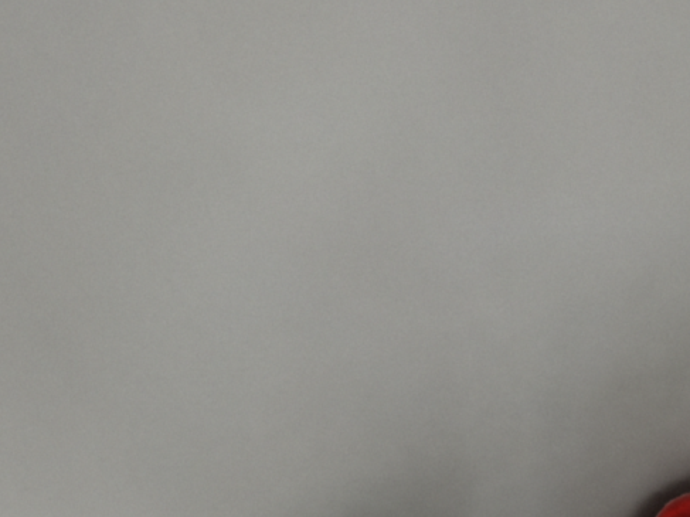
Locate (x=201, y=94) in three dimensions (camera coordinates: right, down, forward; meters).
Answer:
(-0.022, -0.025, 0.081)

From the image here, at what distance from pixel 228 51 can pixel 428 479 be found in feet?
0.260

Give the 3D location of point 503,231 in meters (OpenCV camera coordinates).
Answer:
(0.024, -0.004, 0.082)

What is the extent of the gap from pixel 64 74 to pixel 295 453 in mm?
76

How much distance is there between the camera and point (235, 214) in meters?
0.085

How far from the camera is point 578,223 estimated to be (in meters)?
0.081

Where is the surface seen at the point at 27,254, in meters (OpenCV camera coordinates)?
(-0.057, -0.002, 0.090)

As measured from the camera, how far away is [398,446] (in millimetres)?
92

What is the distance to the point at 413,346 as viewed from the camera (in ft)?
0.287

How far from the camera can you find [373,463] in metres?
0.093

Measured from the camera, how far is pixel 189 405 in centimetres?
9.4

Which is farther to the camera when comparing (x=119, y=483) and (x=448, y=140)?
(x=119, y=483)

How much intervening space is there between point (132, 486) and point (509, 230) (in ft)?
0.282

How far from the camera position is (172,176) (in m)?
0.084

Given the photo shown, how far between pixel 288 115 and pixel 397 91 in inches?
0.64

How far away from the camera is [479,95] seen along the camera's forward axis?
7.8cm

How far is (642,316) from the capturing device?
83 millimetres

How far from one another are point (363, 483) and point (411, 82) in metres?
0.069

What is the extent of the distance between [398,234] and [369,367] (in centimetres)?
2.2
